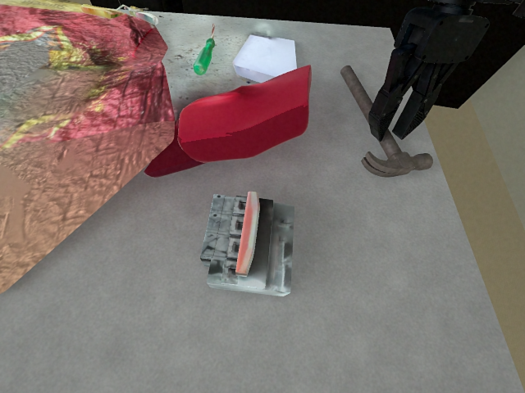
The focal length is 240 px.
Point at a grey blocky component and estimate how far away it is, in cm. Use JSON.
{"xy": [246, 250], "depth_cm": 22.8}
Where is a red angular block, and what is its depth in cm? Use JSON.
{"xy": [228, 115], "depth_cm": 32.9}
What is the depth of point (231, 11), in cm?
152.8
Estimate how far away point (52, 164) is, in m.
0.326
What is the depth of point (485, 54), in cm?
157.6
